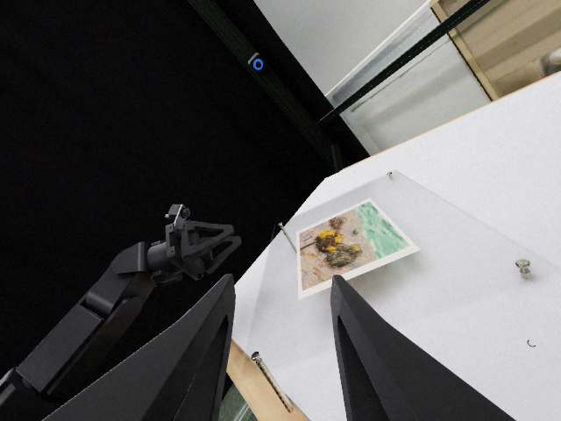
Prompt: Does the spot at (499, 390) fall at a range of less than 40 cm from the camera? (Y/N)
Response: Y

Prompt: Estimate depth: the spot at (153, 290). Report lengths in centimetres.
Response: 137.4 cm

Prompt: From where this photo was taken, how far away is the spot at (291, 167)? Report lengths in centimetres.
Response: 196.4 cm

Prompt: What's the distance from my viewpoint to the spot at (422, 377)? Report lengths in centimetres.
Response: 5.2 cm

